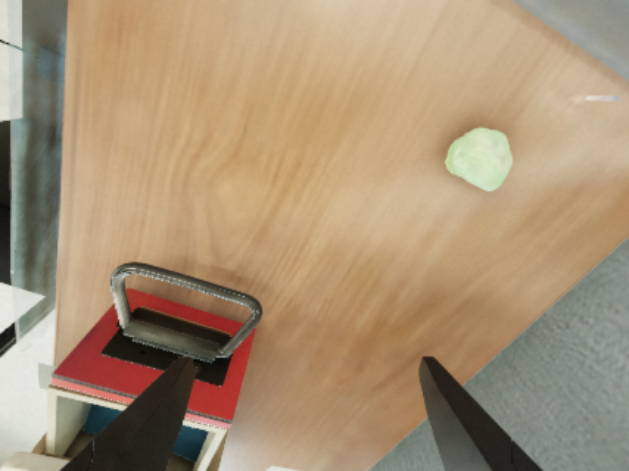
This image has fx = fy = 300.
**Next: depth of pixel (243, 443) minus depth of pixel (142, 346).**
roughly 157 mm

**Of pixel (285, 431) and the drawer seen at (139, 343), which has the smaller depth?**
the drawer seen at (139, 343)

**What's the z-distance of pixel (360, 205) from the camera?**
roughly 214 mm

**Distance of pixel (507, 352) from the lens?**
roughly 288 mm

